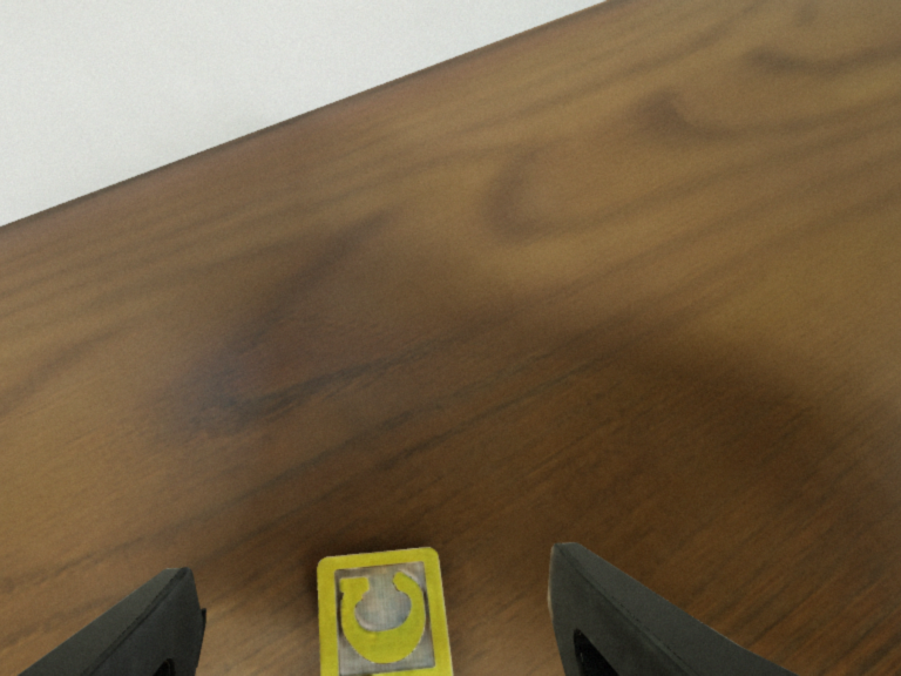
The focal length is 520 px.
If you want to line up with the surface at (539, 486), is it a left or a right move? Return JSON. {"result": "right"}
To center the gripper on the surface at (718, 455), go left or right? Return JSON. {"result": "right"}
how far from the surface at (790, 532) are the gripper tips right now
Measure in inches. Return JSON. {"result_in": 5.7}
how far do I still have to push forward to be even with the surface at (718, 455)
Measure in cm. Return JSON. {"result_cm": 7.0}
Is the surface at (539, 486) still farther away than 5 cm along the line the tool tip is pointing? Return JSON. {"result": true}
